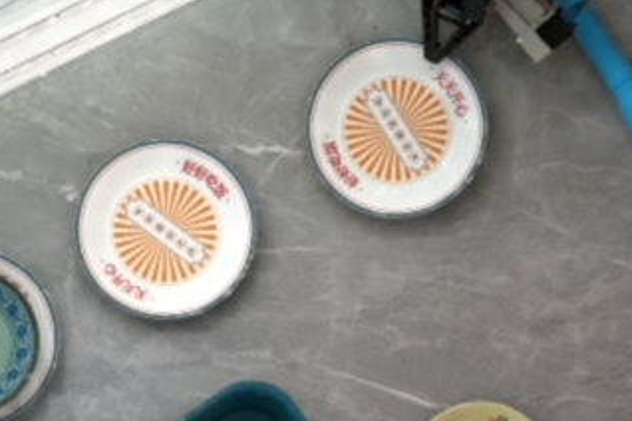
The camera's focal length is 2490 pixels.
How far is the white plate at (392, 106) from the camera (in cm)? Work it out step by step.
True span: about 17.8 cm
Opposite edges: (304, 128), (486, 128)
Span in pixels = 486 - 304 = 182 px
Distance = focal length * true span / span in pixels = 2490 * 17.8 / 182 = 243.5 cm
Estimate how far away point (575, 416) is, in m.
2.446
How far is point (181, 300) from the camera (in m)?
2.431
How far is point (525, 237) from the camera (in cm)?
245.7
